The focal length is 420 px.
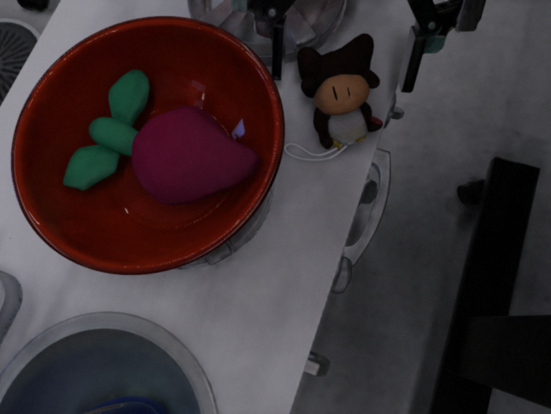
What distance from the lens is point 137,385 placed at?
334 mm

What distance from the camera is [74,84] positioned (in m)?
0.266

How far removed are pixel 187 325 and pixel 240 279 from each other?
47 millimetres

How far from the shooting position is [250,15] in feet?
1.083

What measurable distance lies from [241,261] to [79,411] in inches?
7.08

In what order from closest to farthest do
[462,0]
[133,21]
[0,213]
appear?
[462,0], [133,21], [0,213]

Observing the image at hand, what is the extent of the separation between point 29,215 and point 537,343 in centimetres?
43.0

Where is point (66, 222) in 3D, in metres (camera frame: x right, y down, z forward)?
(-0.122, 0.009, 0.245)

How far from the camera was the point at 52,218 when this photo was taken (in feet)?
0.784

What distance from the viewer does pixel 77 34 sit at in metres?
0.356

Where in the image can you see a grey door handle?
(382, 196)

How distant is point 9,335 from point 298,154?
0.787 ft

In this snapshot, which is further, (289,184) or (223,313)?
(289,184)

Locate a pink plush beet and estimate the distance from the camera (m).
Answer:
[183,139], 0.239 m

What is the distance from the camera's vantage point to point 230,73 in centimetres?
26.7

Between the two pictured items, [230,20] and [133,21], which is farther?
[230,20]

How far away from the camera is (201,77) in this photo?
0.282 meters

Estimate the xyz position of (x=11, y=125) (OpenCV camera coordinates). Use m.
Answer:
(-0.212, -0.066, 0.338)

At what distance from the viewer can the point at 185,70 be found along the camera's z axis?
28.1 centimetres
